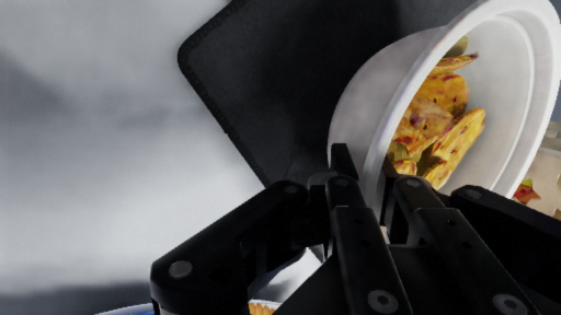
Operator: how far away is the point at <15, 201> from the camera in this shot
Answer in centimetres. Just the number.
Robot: 11.9
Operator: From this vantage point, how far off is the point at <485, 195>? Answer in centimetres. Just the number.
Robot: 11.5
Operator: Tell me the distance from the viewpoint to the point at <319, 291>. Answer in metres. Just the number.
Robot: 0.080
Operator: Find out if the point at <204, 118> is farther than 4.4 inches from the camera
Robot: yes
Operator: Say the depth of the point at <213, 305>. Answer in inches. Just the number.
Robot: 3.0
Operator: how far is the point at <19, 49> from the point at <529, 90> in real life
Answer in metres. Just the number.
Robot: 0.244
